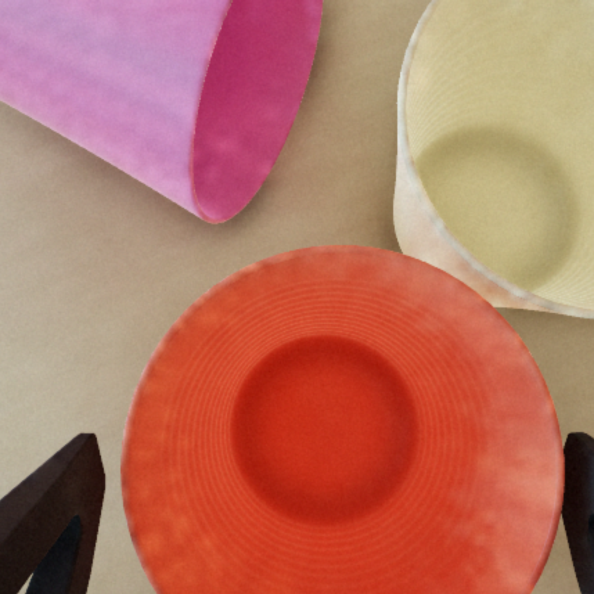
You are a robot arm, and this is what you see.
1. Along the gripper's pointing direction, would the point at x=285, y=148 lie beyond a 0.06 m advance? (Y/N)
Y
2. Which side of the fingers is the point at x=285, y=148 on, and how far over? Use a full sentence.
In the left-right direction, the point at x=285, y=148 is displaced from the claw by 0.4 in to the left.
